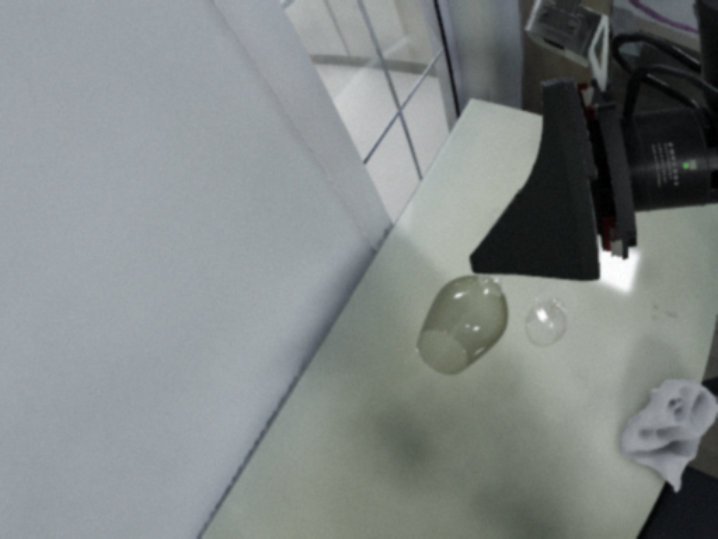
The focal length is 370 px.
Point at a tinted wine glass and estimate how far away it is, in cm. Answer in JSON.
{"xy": [462, 331], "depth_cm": 24.6}
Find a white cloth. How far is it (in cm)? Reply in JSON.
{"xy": [673, 447], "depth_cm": 33.9}
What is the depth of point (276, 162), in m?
0.386
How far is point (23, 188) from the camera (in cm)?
18.0
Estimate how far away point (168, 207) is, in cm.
29.7
